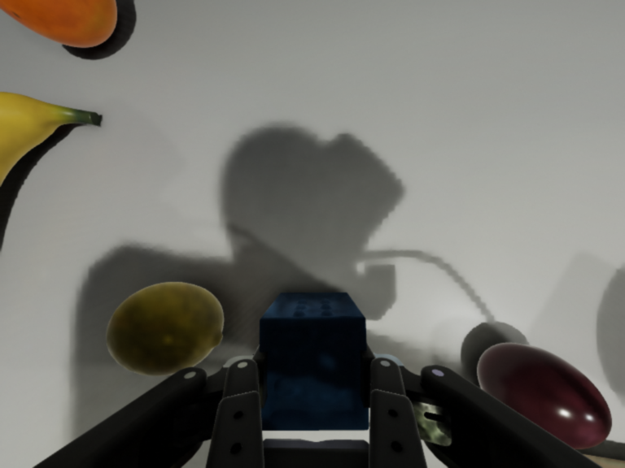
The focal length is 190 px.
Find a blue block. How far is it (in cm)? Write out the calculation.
Pixel: (311, 392)
Edges: (267, 363), (360, 360)
Size in the image = sqrt((360 - 267)^2 + (363 - 360)^2) = 93 px
Actual size ≈ 4.7 cm
Depth = focal length * actual size / size in the image = 190 * 4.7 / 93 = 9.6 cm
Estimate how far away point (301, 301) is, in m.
0.13
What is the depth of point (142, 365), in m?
0.10
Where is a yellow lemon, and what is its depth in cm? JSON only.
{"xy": [146, 319], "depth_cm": 9.9}
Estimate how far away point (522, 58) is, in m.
0.16
